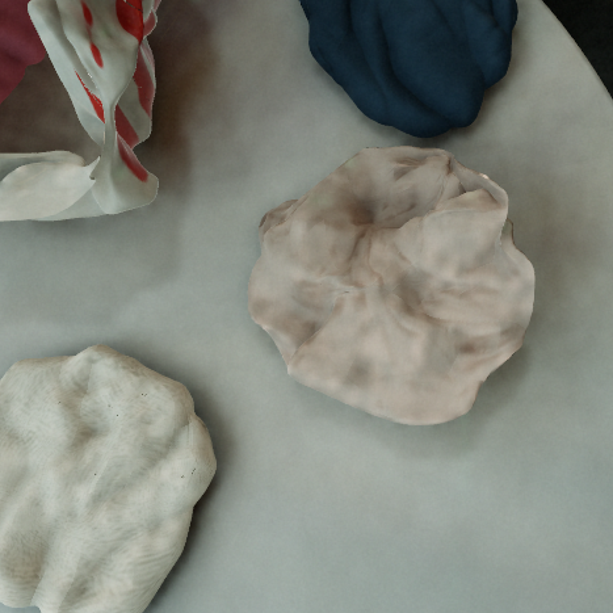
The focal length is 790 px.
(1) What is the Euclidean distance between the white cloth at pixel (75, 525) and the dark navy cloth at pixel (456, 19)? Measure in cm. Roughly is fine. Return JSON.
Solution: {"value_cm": 43}
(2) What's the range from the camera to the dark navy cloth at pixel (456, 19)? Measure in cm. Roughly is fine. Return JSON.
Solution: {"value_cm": 57}
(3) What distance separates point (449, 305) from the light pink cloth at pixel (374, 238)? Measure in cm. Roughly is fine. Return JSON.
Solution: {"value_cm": 7}
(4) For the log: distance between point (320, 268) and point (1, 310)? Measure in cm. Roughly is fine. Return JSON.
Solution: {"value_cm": 23}
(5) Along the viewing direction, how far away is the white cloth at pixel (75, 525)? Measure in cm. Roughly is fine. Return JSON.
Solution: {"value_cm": 48}
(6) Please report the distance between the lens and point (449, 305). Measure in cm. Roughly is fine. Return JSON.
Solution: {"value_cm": 48}
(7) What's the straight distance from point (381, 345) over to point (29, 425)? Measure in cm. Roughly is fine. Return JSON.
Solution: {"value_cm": 23}
